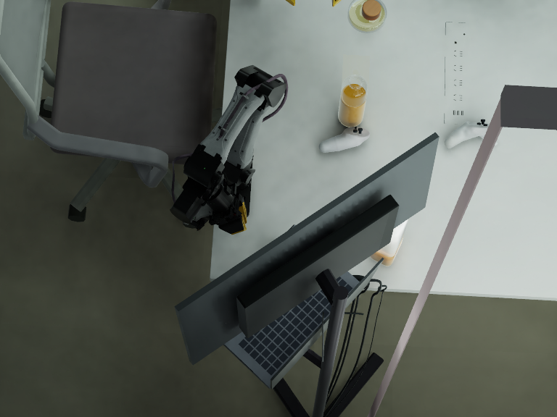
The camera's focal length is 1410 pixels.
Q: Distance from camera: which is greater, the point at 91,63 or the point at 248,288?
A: point at 91,63
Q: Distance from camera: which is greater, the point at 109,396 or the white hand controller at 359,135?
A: point at 109,396
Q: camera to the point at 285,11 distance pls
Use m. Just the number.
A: 3.72
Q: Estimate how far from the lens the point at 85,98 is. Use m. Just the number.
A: 3.91
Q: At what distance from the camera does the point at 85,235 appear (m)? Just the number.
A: 4.27
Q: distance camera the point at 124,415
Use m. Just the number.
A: 4.08
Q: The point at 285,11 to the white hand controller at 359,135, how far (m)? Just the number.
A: 0.42
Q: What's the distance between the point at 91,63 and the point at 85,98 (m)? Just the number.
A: 0.11
